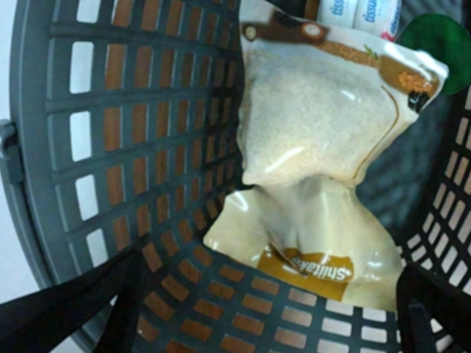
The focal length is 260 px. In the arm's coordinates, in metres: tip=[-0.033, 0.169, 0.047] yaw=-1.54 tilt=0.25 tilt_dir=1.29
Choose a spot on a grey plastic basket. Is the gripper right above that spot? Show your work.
Grey plastic basket: at (36, 66)
Going straight down, the gripper lands at: (304, 201)
Offset right in the image ≈ -0.107 m
Offset up in the image ≈ 0.079 m
Image right, in the arm's axes = (cos(yaw), sin(yaw)) = (cos(-1.54), sin(-1.54)) = (0.031, -1.000)
Image up, in the arm's axes = (-sin(yaw), cos(yaw)) = (1.000, 0.031)
Move = offset right × image right + offset up × image up = -0.107 × (0.031, -1.000) + 0.079 × (1.000, 0.031) = (0.076, 0.109) m
Target = tip + move = (-0.033, 0.169) + (0.076, 0.109) = (0.043, 0.278) m
Length of the move = √(0.076² + 0.109²) = 0.133 m
Lined up (within 0.02 m)? 0.133 ≥ 0.02, so no
